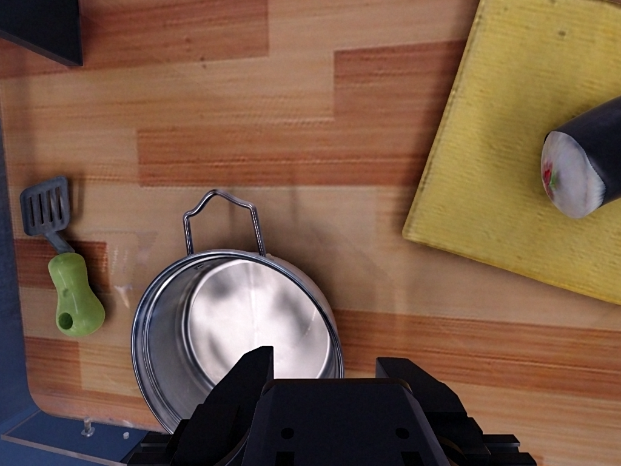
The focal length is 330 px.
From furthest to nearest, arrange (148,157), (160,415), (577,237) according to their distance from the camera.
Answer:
1. (148,157)
2. (160,415)
3. (577,237)

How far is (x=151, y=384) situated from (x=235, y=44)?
0.544 ft

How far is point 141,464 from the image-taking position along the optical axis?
0.264 feet

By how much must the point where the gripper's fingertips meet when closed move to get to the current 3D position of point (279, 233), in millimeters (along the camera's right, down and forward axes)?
(-20, -54, 36)

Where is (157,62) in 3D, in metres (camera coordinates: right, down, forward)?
(-0.077, -0.086, 0.169)

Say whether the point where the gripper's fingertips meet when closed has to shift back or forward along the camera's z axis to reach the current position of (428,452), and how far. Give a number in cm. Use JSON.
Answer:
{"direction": "back", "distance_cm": 8.5}

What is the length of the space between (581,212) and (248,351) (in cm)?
15.4

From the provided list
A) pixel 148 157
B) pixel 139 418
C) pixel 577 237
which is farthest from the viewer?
pixel 139 418

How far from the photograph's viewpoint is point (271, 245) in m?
0.167

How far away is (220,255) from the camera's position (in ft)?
0.468

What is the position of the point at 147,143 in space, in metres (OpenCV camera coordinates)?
(-0.085, -0.047, 0.175)

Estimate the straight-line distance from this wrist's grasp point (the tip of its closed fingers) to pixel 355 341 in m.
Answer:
0.038

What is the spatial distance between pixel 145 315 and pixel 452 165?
0.150 metres

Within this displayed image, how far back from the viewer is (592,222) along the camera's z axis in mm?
129

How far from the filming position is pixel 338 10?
0.486 feet

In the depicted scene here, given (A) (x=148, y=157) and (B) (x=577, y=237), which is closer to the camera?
(B) (x=577, y=237)

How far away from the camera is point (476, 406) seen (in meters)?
0.155

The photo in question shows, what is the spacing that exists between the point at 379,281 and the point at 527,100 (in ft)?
0.309

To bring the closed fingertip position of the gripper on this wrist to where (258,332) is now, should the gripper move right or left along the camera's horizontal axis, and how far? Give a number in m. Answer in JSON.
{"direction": "left", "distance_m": 0.031}

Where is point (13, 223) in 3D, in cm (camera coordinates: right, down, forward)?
(-17.7, -0.6, 19.9)

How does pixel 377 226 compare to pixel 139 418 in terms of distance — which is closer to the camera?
pixel 377 226

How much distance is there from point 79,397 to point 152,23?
0.216 m

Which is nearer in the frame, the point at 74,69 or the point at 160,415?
the point at 160,415

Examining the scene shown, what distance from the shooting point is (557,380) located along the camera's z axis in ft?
0.481

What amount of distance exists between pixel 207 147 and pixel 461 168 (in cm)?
11.9

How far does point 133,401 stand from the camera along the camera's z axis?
0.640 ft

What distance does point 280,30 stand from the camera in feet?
0.507
